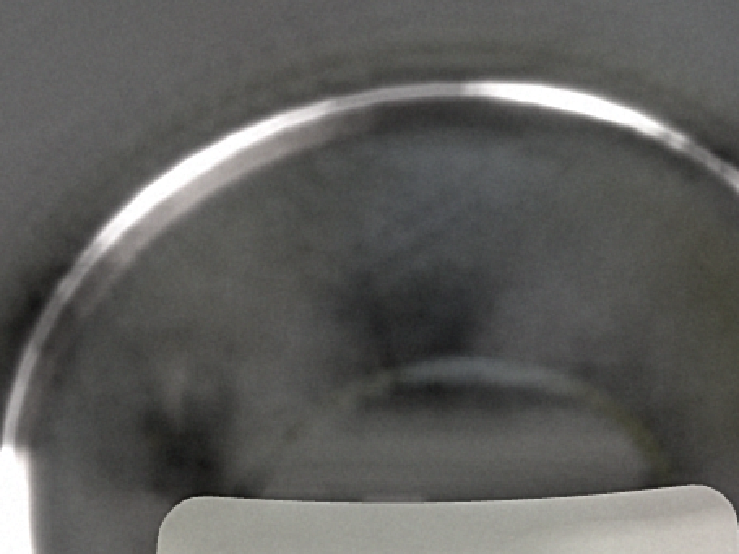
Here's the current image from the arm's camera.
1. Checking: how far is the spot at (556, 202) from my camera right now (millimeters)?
107mm
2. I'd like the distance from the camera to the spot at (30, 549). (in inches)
4.5in
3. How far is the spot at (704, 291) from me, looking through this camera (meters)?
0.108m
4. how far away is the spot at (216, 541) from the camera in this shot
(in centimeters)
8.4cm
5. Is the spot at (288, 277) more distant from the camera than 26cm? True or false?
false
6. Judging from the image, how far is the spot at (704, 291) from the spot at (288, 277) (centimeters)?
6.9cm
